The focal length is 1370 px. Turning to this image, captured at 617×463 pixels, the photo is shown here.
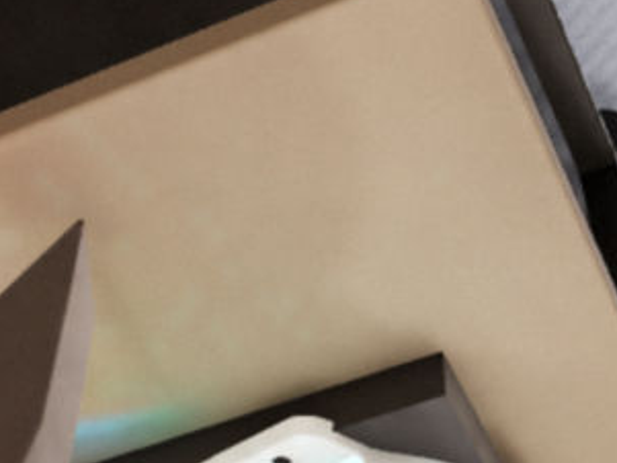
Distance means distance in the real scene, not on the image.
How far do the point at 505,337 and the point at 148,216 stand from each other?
147 mm

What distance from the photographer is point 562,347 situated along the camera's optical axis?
1.764ft

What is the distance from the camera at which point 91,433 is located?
57.3 cm

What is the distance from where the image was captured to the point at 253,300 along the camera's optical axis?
1.731ft

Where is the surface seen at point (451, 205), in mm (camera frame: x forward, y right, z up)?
(498, 52, 9)

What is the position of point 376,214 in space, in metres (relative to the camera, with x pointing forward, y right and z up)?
(0.501, 0.025, 0.006)

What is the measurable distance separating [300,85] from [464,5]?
0.206 feet

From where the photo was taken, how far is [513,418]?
561 millimetres

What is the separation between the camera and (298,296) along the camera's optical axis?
1.725ft

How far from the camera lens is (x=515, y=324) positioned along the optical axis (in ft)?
1.74

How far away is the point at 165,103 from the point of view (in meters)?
0.47

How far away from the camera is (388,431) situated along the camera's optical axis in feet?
1.75

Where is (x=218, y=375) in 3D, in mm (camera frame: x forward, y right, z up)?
(552, -36, -58)

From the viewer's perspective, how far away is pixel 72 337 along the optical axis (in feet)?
0.49
